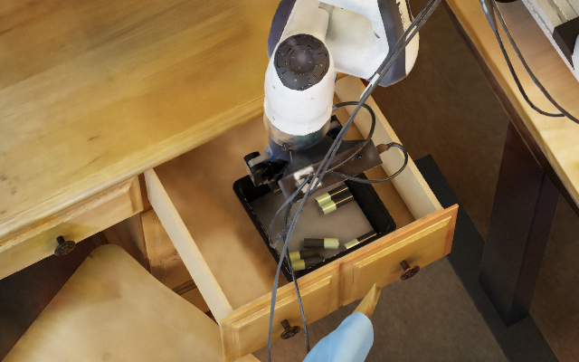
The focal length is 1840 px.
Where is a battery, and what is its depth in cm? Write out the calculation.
Pixel: (341, 199)
Endpoints: (321, 211), (352, 195)
Size in pixels = sqrt((352 - 321)^2 + (211 - 195)^2) = 35 px
Physical size ≈ 5.0 cm
Depth = focal length * physical size / size in pixels = 1840 * 5.0 / 35 = 262.9 cm
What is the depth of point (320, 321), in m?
3.166
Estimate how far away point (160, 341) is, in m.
2.723
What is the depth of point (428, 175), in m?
3.163
